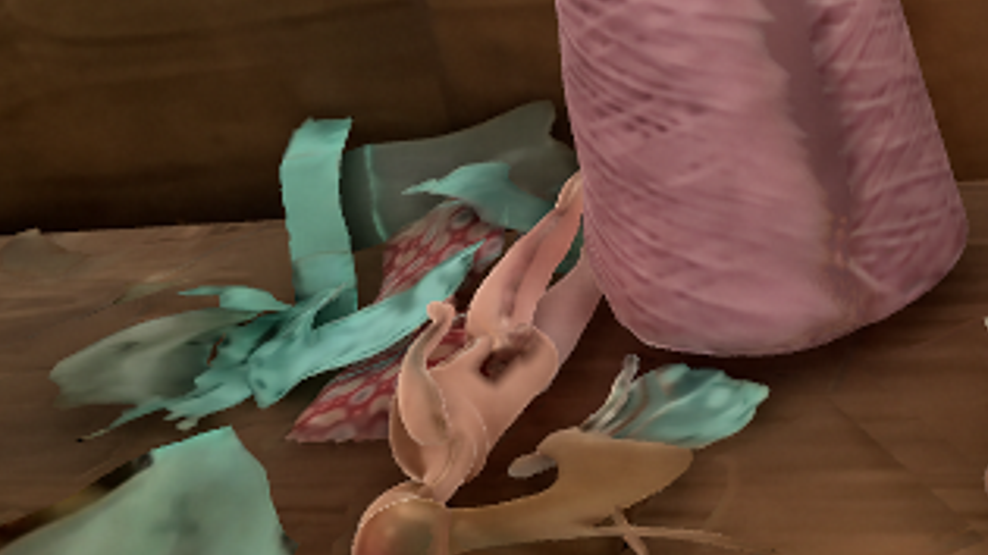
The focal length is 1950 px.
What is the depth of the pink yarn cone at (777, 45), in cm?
62.6
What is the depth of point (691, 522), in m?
0.56
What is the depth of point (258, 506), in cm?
54.7
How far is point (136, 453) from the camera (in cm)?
67.4
